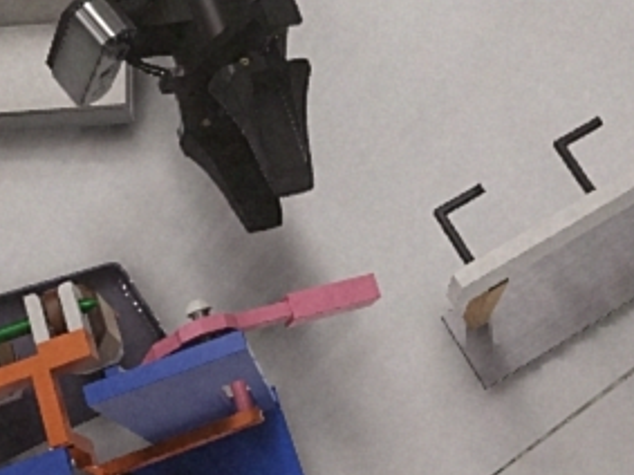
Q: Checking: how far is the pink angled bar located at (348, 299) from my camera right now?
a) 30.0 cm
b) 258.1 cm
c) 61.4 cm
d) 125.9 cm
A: c
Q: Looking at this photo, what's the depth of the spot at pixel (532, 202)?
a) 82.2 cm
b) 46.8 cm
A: a
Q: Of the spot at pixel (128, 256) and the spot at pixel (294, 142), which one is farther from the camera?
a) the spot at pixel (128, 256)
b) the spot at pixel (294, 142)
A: a
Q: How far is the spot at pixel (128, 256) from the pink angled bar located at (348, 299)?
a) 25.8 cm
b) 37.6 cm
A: a
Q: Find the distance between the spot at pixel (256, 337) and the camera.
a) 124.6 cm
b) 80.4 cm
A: b
